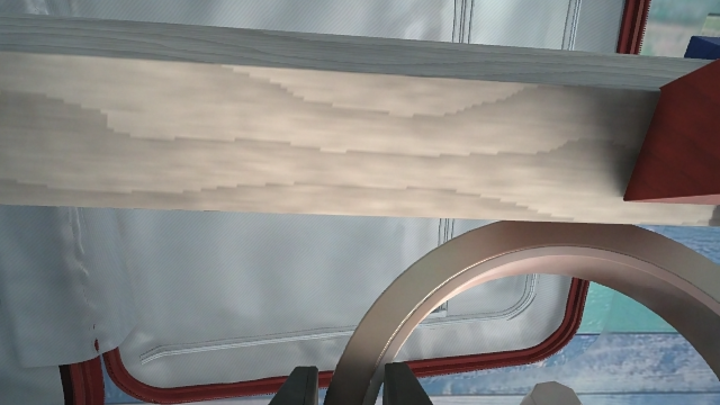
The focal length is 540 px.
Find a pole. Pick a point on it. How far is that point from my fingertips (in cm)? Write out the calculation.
Where the fingertips would meet: at (351, 390), depth ≈ 9.8 cm
Pole: at (197, 97), depth ≈ 5.8 cm
Forward = object depth − fingertip depth = 5.8 − 9.8 = -4.0 cm
Right of the fingertips ≈ -1.6 cm
Down from the fingertips ≈ -4.5 cm
Straight-line distance = √(forward² + right² + down²) = √((-4.0)² + (-1.6)² + (-4.5)²) = 6.2 cm
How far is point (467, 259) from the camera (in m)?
0.100
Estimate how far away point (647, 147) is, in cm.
6.4
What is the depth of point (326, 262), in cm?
46.4
